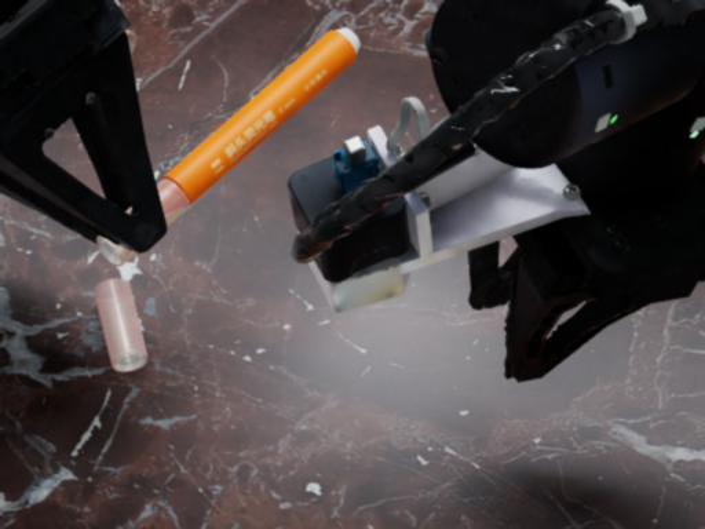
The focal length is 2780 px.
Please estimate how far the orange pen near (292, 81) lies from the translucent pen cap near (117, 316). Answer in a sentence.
A straight line from the orange pen near (292, 81) to the translucent pen cap near (117, 316) would be 11.5 centimeters long.
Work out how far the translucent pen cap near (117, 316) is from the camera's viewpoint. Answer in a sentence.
The camera's distance to the translucent pen cap near (117, 316) comes out to 108.6 centimeters.
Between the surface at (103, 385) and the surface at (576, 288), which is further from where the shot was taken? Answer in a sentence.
From the camera's viewpoint, the farther of the surface at (576, 288) and the surface at (103, 385) is the surface at (103, 385).
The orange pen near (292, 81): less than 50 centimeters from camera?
no
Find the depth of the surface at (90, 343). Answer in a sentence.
The estimated depth of the surface at (90, 343) from the camera is 109.8 centimeters.
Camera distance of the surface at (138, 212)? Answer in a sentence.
Measured from the camera, the surface at (138, 212) is 102.9 centimeters away.
